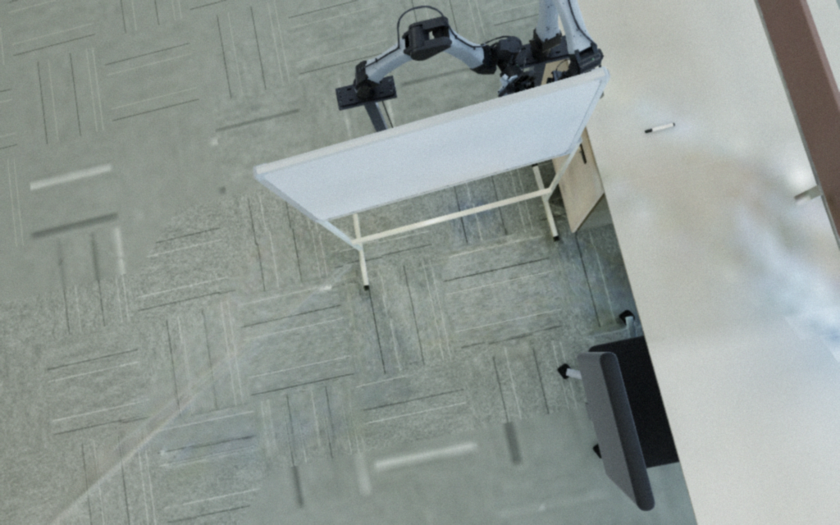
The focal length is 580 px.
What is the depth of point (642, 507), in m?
1.59
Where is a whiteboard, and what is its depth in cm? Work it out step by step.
Location: (458, 152)
Edge pixels: (281, 197), (594, 108)
Apparent size = √((594 - 281)² + (197 - 108)²) = 325 px
Actual size ≈ 90.5 cm
Depth = focal length × actual size / apparent size = 580 × 90.5 / 325 = 161.5 cm
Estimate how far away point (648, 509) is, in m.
1.58
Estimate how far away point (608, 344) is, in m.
2.14
